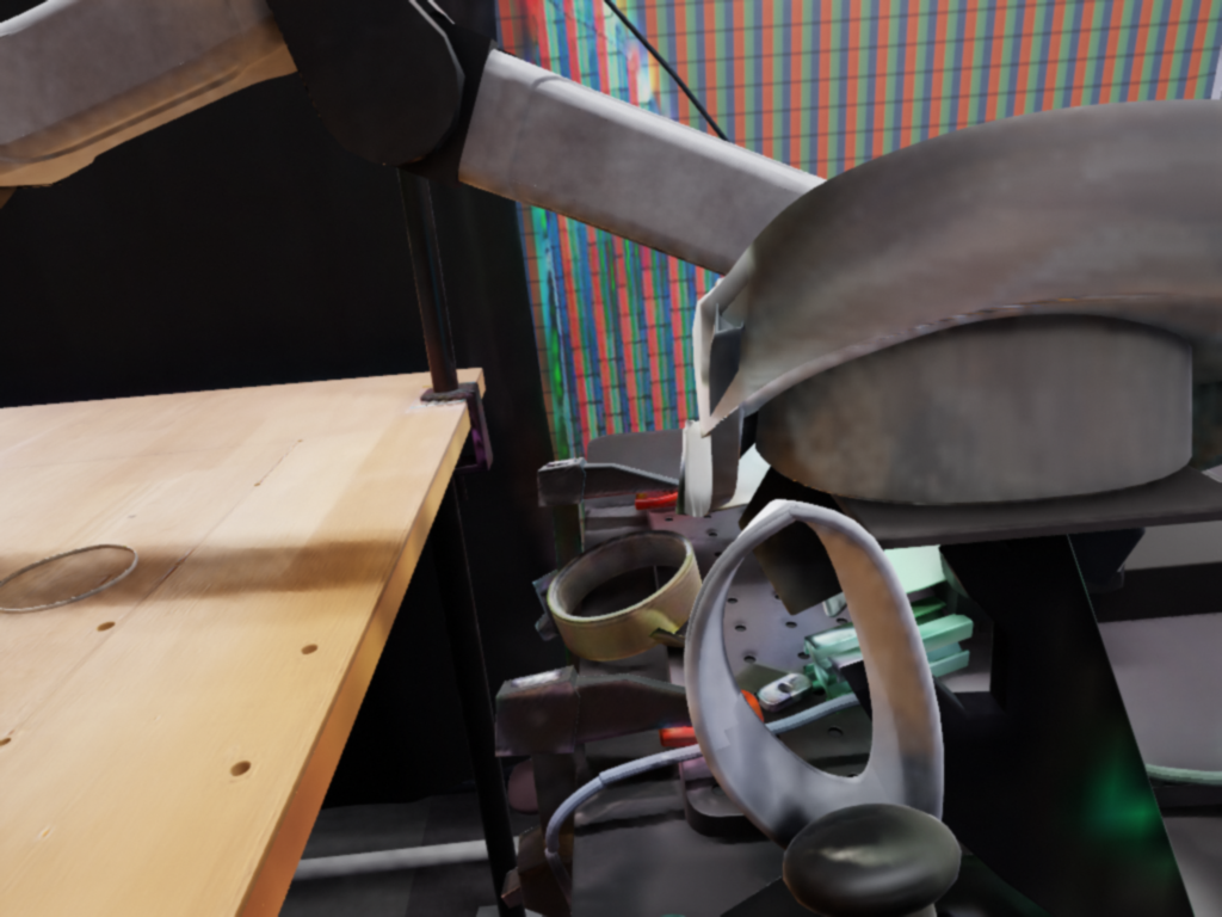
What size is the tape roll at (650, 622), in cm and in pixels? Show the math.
True span ≈ 8.0 cm
Opposite edges: (551, 610), (701, 581)
Apparent span = √((701 − 551)² + (610 − 581)²) = 153 px
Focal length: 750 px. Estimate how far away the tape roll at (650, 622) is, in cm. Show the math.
Depth = focal length × true span / apparent span = 750 × 8.0 / 153 = 39.2 cm
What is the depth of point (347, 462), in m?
0.63
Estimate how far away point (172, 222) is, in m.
0.85
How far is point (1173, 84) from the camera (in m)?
1.04
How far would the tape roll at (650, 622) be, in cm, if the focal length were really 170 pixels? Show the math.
Depth = focal length × true span / apparent span = 170 × 8.0 / 153 = 8.9 cm
